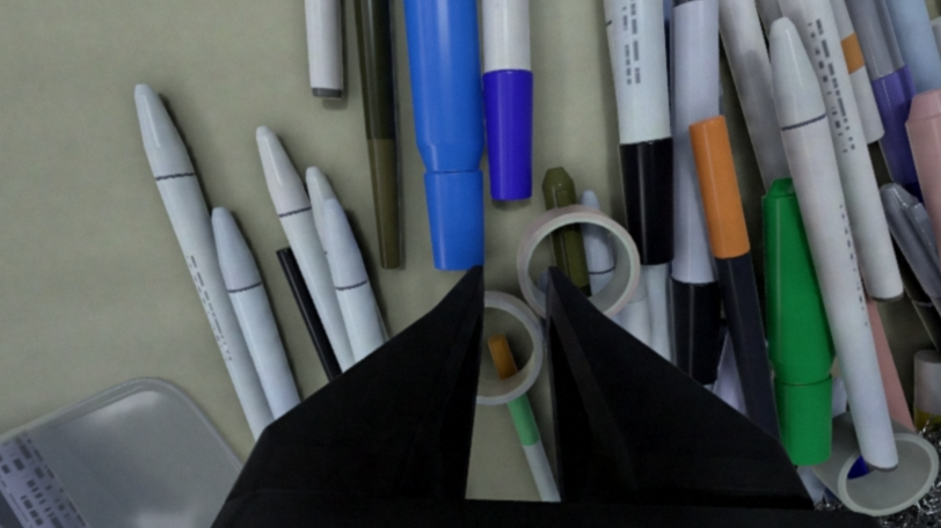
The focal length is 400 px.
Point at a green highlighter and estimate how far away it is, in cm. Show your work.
Location: (795, 334)
Endpoints: (762, 196), (809, 384)
Size in the image = sqrt((809 - 762)**2 + (384 - 196)**2) = 194 px
Actual size ~ 7.7 cm
Depth = focal length * actual size / size in the image = 400 * 7.7 / 194 = 15.9 cm
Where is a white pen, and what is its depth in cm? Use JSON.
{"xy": [815, 189], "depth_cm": 13.1}
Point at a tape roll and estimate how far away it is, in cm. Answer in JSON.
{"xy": [626, 251], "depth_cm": 14.1}
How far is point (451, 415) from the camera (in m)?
0.098
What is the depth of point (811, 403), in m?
0.159
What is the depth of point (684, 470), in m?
0.044
